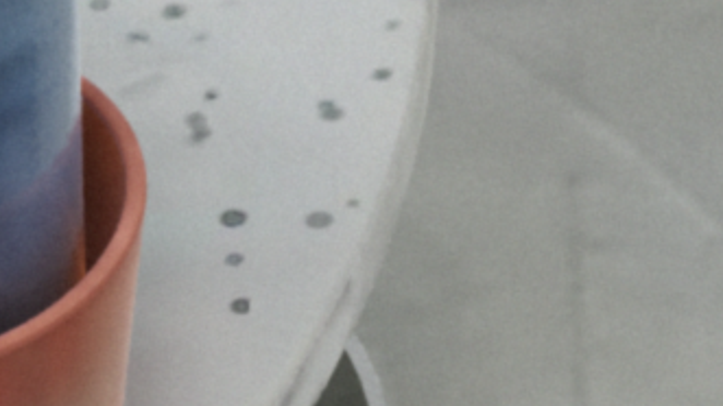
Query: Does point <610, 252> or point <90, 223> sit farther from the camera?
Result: point <610, 252>
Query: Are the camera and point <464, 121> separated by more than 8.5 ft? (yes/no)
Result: no
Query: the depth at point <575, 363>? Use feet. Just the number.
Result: 4.9
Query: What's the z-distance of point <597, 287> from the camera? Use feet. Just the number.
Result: 4.9
